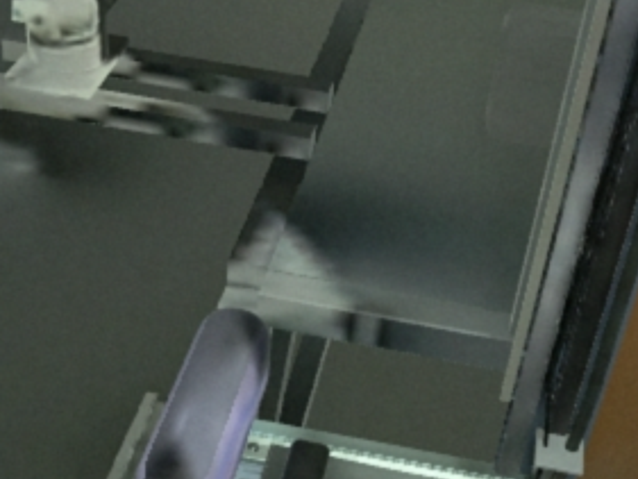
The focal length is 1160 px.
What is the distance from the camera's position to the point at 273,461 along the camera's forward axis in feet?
2.974

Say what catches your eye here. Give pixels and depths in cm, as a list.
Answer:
- lilac pouch [210, 402]: 82.8 cm

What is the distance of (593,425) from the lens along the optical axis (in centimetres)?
89.0

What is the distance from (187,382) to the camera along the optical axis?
2.778 feet

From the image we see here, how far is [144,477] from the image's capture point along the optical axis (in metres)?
0.781

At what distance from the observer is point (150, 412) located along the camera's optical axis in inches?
37.38

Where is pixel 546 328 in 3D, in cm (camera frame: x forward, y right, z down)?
(83.4, 16.3, 6.4)

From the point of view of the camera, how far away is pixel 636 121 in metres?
0.731

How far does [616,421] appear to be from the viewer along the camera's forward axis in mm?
884

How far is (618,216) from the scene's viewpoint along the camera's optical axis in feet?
2.530

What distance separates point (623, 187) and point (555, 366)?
0.502 ft

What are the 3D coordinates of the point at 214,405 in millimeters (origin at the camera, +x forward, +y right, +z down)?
(827, -75, 119)
